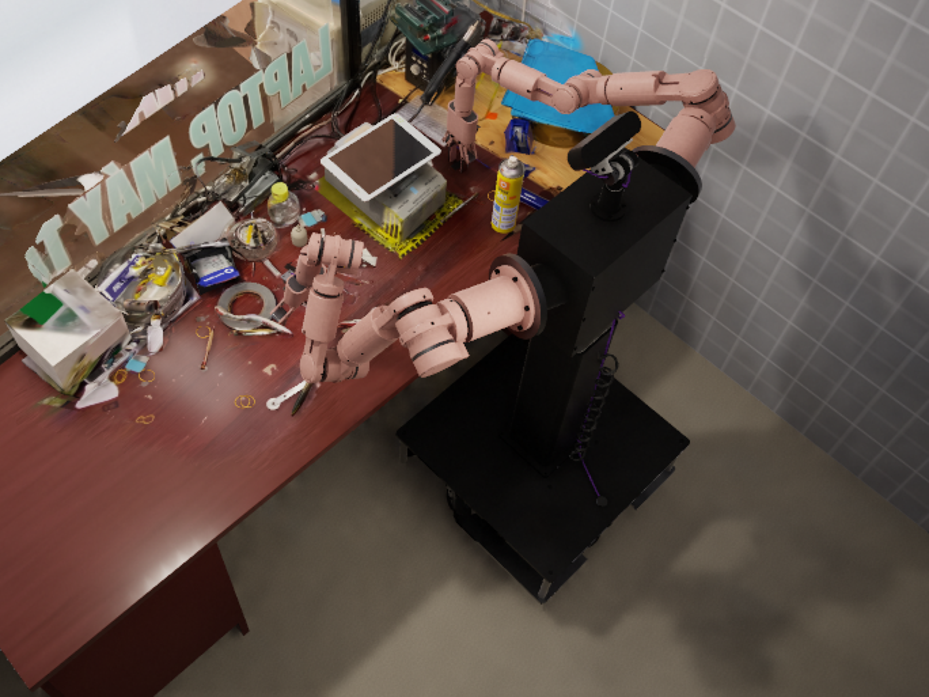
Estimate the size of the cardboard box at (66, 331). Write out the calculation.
True size ~ 21.0 cm
Endpoints: (32, 358), (107, 300)
Apparent size = sqrt((107 - 32)**2 + (358 - 300)**2) = 95 px
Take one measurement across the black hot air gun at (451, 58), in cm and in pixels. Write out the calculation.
True size ~ 25.0 cm
Endpoints: (423, 100), (477, 21)
Apparent size = sqrt((477 - 423)**2 + (100 - 21)**2) = 96 px
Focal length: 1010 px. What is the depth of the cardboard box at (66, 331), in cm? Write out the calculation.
Distance from the camera = focal length * true size / apparent size = 1010 * 21.0 / 95 = 223.3 cm
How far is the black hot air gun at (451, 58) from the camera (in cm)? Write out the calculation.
Distance from the camera = focal length * true size / apparent size = 1010 * 25.0 / 96 = 263.0 cm
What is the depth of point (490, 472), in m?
2.667
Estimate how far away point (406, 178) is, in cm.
252.4
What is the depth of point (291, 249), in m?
2.519
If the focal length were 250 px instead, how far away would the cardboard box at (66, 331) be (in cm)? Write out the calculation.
Distance from the camera = focal length * true size / apparent size = 250 * 21.0 / 95 = 55.3 cm
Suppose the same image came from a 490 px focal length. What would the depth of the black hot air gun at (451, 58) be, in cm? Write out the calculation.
Distance from the camera = focal length * true size / apparent size = 490 * 25.0 / 96 = 127.6 cm
